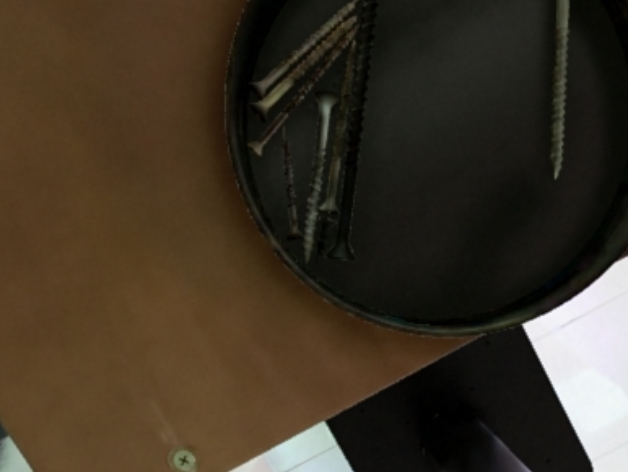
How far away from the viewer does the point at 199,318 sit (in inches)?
5.66

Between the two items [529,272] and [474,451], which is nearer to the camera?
[529,272]

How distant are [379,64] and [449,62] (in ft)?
0.068

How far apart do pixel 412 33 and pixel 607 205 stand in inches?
3.08

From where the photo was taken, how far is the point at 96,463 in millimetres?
141

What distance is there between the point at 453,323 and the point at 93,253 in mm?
113

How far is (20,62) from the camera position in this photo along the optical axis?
14.9 cm

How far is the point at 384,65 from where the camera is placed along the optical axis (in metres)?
0.146

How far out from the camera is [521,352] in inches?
44.51

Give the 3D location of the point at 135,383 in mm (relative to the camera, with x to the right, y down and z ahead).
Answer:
(-57, 49, 143)

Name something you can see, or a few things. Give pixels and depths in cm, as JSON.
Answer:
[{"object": "silver screw", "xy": [326, 103], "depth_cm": 14.0}, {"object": "round black container", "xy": [477, 233], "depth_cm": 14.2}]

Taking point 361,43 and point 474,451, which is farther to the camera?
point 474,451

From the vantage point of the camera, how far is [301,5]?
14.7cm

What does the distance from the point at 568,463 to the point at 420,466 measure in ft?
1.282

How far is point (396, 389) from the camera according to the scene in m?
1.129

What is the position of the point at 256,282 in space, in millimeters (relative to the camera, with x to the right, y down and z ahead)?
(-18, 17, 144)

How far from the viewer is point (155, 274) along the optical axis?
145 millimetres
